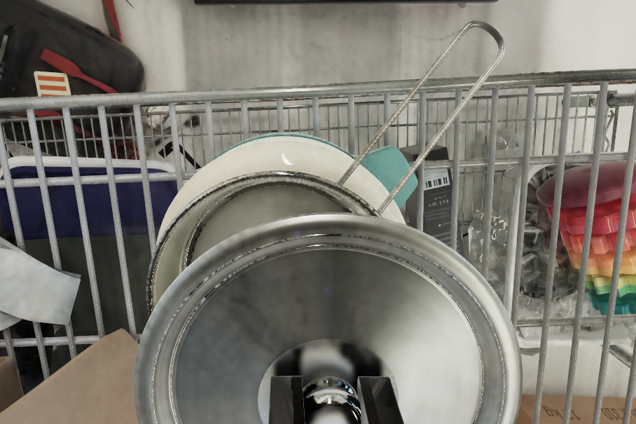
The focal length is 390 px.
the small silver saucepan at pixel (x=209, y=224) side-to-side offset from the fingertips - 4 cm to the left
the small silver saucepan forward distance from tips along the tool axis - 8 cm
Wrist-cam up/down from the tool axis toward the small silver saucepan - up
